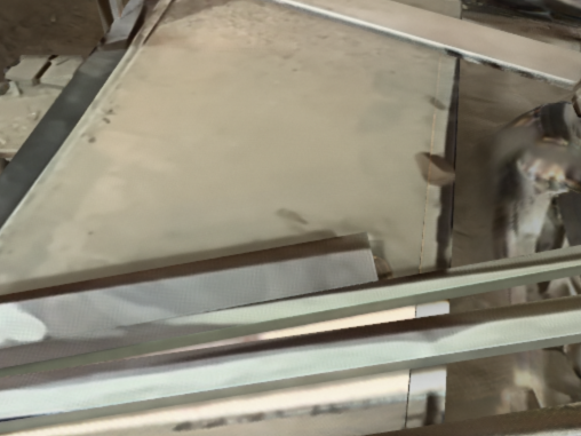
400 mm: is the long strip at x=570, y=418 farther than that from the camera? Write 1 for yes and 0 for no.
1
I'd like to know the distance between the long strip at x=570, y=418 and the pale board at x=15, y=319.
Roughly 578 mm.
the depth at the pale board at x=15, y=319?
Roughly 550 mm.
